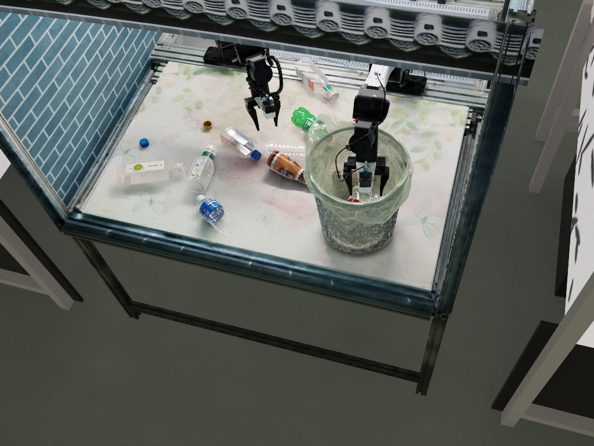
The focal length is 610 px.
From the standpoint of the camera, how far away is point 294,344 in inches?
88.99

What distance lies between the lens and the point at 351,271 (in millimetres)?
1719

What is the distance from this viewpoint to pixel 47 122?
5.888 feet

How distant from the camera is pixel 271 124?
2.054 meters

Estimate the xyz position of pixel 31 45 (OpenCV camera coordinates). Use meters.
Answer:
(-0.721, -0.482, 1.664)

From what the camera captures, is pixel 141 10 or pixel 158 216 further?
pixel 158 216

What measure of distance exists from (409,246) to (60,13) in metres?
1.074

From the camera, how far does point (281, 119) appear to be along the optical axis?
206.2cm

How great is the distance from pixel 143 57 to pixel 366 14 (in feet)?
4.894

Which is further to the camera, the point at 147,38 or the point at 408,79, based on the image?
the point at 147,38

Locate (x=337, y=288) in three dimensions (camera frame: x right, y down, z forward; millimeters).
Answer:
(114, 182, 1707)

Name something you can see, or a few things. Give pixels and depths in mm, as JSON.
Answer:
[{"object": "grey bin", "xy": [322, 213], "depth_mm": 1652}, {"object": "clear square plastic bottle", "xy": [133, 177], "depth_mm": 1918}]

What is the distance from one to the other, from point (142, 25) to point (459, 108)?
4.005 feet

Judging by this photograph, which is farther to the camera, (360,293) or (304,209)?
(304,209)

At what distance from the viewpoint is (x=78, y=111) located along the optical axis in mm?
1923

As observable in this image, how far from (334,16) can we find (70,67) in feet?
3.790

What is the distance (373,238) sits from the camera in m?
1.675

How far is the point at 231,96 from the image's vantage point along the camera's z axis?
2.145 meters
